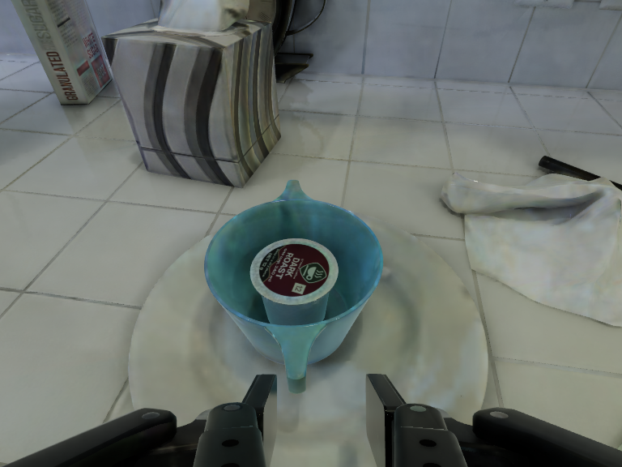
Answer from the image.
1. Need the farther of the crumpled napkin located at (x=551, y=266) and the sugar carton located at (x=68, y=46) from the camera.
sugar carton
2. What distance is there between the sugar carton located at (x=68, y=46) and the striped tissue box located at (x=191, y=95) in millimetres?
288
3. Give the depth of the small white container located at (x=298, y=266) relative to the camera. Use millimetres.
217
4. Checking: how far is pixel (x=305, y=70) from my camera right now in millimetres?
610
